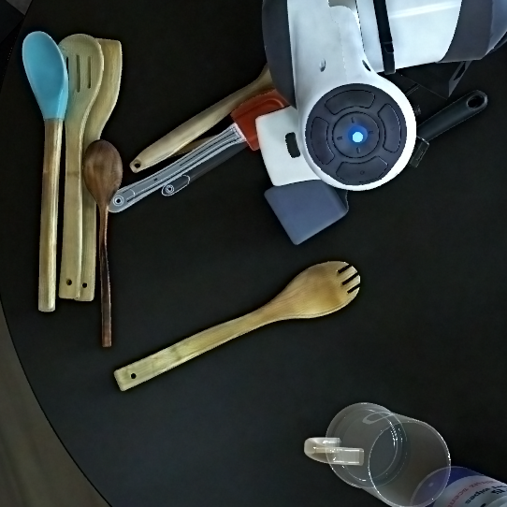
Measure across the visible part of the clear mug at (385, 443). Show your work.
Real size ≈ 8.7 cm
Endpoints: (362, 489), (400, 415)
Apparent size = √((400 - 362)² + (489 - 415)²) = 83 px
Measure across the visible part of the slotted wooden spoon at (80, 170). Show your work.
Real size ≈ 25.1 cm
Endpoints: (80, 33), (81, 252)
Apparent size = √((81 - 80)² + (252 - 33)²) = 219 px
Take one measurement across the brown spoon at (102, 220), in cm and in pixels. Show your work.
Real size ≈ 22.6 cm
Endpoints: (102, 139), (102, 344)
Apparent size = 344 - 139 = 205 px
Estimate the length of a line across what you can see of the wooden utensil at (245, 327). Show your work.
Real size ≈ 29.8 cm
Endpoints: (121, 390), (357, 271)
Apparent size = √((357 - 121)² + (390 - 271)²) = 264 px
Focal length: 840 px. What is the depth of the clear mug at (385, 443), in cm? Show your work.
Distance = focal length × real size / apparent size = 840 × 8.7 / 83 = 88.0 cm
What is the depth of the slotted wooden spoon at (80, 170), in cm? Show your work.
Distance = focal length × real size / apparent size = 840 × 25.1 / 219 = 96.3 cm
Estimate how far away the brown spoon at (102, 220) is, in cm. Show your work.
Distance = focal length × real size / apparent size = 840 × 22.6 / 205 = 92.6 cm
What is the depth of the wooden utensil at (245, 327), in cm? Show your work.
Distance = focal length × real size / apparent size = 840 × 29.8 / 264 = 94.8 cm
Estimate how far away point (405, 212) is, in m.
1.002
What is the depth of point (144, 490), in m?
0.909
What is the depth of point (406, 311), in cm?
98.4
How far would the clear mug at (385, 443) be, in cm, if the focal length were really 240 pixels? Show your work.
Distance = focal length × real size / apparent size = 240 × 8.7 / 83 = 25.2 cm
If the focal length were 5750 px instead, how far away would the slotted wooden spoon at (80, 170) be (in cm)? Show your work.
Distance = focal length × real size / apparent size = 5750 × 25.1 / 219 = 659.0 cm
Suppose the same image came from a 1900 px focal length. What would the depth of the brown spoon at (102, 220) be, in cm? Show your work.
Distance = focal length × real size / apparent size = 1900 × 22.6 / 205 = 209.5 cm
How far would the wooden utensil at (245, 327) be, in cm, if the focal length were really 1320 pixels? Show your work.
Distance = focal length × real size / apparent size = 1320 × 29.8 / 264 = 149.0 cm
